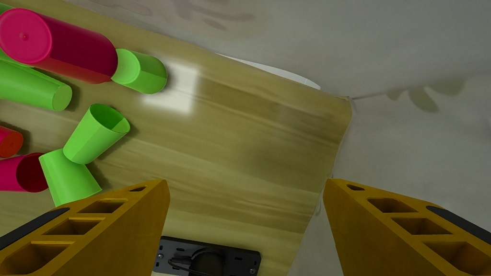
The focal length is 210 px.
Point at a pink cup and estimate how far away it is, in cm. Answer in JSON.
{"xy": [56, 46], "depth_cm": 17.0}
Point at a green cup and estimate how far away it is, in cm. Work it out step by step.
Position in the image: (107, 122)
Edges: (80, 163), (115, 109)
Span in the image = √((115 − 80)² + (163 − 109)²) = 64 px
Real span ≈ 9.6 cm
Distance from the camera = focal length × real span / span in the image = 210 × 9.6 / 64 = 31.5 cm
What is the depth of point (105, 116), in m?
0.333
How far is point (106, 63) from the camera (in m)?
0.230
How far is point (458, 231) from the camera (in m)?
0.055
